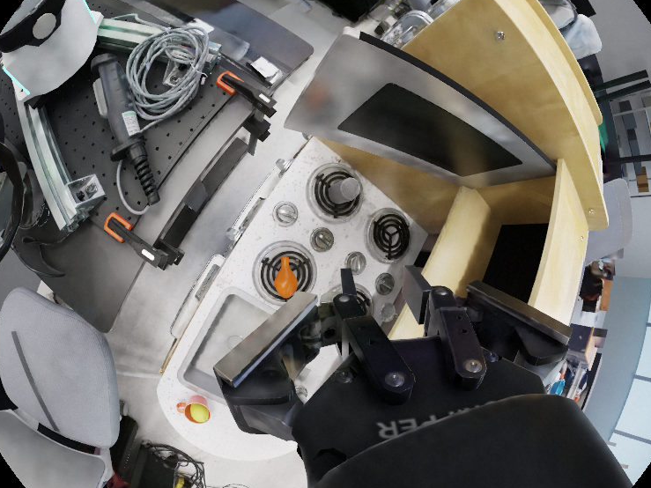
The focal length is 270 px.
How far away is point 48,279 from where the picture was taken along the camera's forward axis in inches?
9.94

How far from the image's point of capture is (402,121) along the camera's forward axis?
24.0 cm

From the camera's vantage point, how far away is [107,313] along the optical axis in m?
0.294

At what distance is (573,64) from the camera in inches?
10.22

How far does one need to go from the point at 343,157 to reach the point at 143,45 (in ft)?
1.499

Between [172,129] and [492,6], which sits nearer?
[492,6]

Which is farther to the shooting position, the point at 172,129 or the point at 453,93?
the point at 172,129

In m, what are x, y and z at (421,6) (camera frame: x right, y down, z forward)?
(0.366, -0.913, 0.699)

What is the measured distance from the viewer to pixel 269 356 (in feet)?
0.291

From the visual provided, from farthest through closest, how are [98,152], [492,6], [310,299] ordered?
[98,152] → [492,6] → [310,299]

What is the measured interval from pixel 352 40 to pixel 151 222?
13.12 inches

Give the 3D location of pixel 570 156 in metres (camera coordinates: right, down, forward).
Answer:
(0.304, -0.109, 0.223)

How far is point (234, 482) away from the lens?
0.997 metres

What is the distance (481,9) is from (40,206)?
2.000 ft

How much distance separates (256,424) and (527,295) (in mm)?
413

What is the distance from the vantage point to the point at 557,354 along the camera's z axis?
2.68 inches

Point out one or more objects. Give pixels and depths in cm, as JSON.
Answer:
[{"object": "orange cup", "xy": [191, 401], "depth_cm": 43.4}, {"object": "chair", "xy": [91, 369], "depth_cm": 44.3}, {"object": "microwave door", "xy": [442, 124], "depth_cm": 22.8}, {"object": "coiled grey cable", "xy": [201, 49], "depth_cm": 27.8}, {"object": "enabling switch", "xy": [120, 105], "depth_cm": 25.3}]

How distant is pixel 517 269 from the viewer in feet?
1.187
